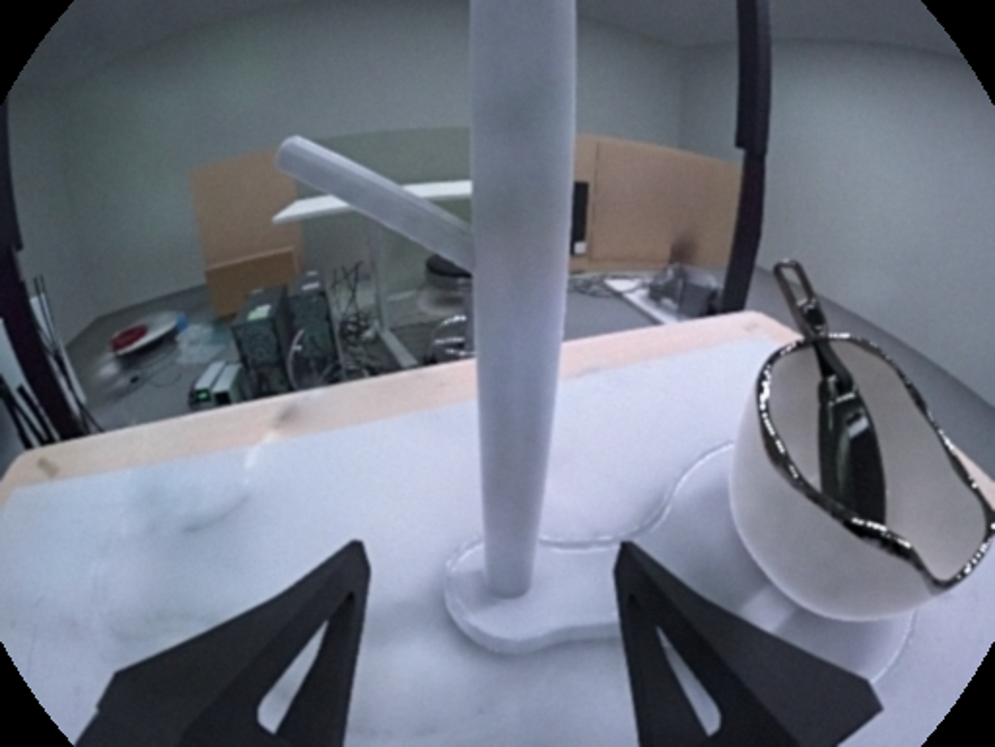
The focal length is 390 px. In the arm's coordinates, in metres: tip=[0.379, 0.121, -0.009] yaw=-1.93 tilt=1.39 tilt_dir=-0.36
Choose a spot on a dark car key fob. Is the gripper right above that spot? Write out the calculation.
Dark car key fob: pixel (844, 456)
Where the gripper would land: (493, 624)
Offset right in the picture ≈ 0.146 m
Offset up in the picture ≈ 0.022 m
Picture right, in the arm's axes = (cos(yaw), sin(yaw)) = (cos(-1.93), sin(-1.93)) = (-0.352, -0.936)
Picture up, in the arm's axes = (-sin(yaw), cos(yaw)) = (0.936, -0.352)
Move = offset right × picture right + offset up × picture up = 0.146 × (-0.352, -0.936) + 0.022 × (0.936, -0.352) = (-0.031, -0.144) m
New position = tip + move = (0.379, 0.121) + (-0.031, -0.144) = (0.348, -0.023) m
Distance to move = √((-0.031)² + (-0.144)²) = 0.147 m
Lined up (within 0.02 m)? 0.147 ≥ 0.02, so no
